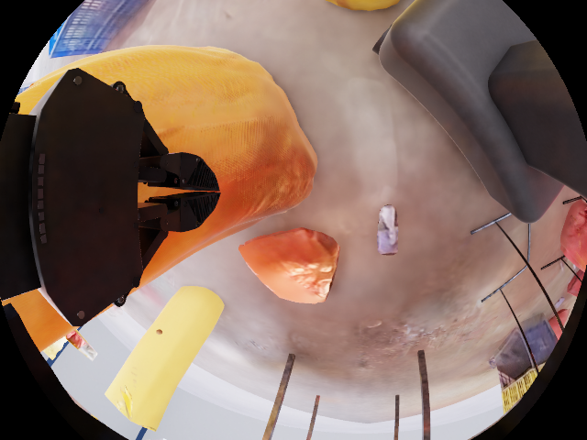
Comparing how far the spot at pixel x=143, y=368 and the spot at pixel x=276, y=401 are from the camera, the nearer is the spot at pixel x=143, y=368.
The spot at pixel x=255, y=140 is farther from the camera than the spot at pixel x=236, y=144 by 0.042m.
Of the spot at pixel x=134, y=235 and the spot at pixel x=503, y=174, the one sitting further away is the spot at pixel x=503, y=174.
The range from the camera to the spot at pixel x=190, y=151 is 0.166m.
